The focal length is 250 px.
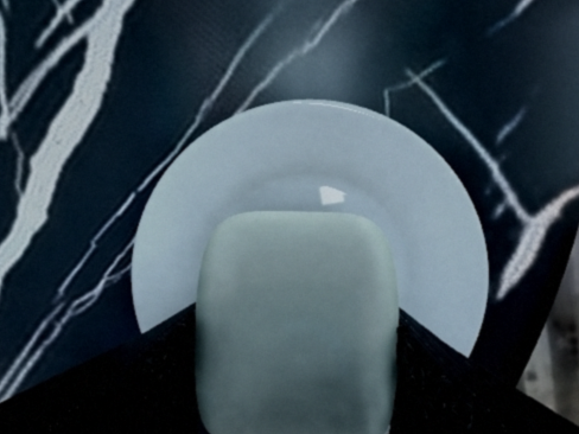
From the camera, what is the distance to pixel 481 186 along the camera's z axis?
0.11m

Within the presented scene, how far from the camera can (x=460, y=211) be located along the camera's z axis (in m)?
0.10

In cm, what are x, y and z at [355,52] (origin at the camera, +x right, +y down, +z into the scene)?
(3.1, -7.7, 11.4)

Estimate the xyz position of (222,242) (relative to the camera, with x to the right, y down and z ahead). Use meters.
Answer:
(-0.019, 0.008, 0.073)

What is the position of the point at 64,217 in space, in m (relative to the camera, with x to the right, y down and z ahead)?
(-0.110, 0.000, 0.125)

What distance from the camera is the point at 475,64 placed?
0.366 ft

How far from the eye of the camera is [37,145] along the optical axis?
12.4cm

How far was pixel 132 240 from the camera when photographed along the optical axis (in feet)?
0.41

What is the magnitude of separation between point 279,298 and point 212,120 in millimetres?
93

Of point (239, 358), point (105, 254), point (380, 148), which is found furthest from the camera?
point (105, 254)

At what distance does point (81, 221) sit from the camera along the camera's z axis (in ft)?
0.41

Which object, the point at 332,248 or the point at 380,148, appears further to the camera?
the point at 380,148

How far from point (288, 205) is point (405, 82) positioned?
0.260 feet

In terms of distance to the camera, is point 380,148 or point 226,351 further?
point 380,148

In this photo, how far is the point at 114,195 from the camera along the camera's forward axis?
4.87 inches

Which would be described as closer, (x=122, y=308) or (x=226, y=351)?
(x=226, y=351)

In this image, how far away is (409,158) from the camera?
0.336 ft

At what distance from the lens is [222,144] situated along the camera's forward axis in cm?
10.6

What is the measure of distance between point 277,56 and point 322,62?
21 millimetres

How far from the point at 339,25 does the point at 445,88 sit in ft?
0.19

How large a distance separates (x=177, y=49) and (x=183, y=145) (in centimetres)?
4.5

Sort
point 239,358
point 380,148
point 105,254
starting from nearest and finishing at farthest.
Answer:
1. point 239,358
2. point 380,148
3. point 105,254

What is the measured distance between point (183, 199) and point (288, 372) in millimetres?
81
